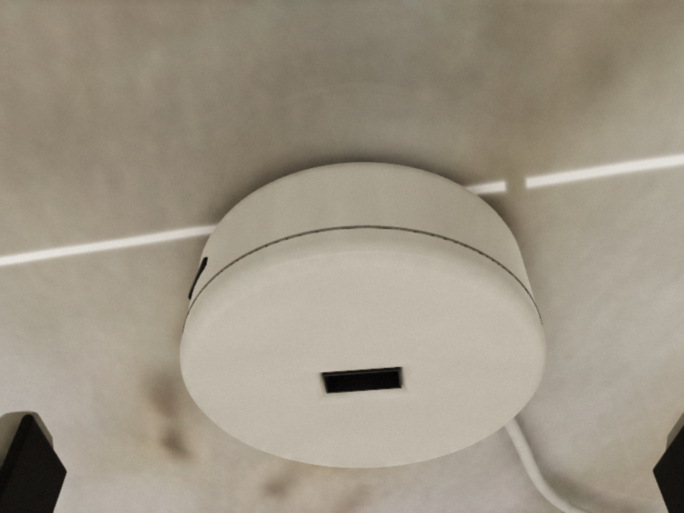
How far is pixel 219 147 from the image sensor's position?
9.7cm

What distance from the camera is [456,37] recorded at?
0.09 metres

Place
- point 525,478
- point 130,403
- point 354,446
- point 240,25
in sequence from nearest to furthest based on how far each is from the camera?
point 240,25 < point 354,446 < point 130,403 < point 525,478

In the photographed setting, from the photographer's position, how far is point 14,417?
3.42 inches

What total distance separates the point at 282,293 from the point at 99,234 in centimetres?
4.3

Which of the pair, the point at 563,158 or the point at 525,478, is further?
the point at 525,478

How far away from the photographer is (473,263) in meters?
0.09

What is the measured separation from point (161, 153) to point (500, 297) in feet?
0.18

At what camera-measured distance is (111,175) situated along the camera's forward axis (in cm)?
10.1

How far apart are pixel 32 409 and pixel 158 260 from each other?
6.4 centimetres

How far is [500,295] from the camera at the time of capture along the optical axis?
87 millimetres

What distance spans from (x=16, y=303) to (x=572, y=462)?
0.465 feet

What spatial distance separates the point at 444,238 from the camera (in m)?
0.09

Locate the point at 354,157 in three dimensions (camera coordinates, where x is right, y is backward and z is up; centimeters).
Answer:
(0.2, -9.9, 1.6)

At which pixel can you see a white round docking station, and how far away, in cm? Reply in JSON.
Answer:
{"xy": [302, 355], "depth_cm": 9.7}

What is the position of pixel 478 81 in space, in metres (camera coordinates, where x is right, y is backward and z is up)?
(0.020, -0.090, 0.025)

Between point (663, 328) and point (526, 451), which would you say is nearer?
point (663, 328)

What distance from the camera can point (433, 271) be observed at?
8.4 centimetres
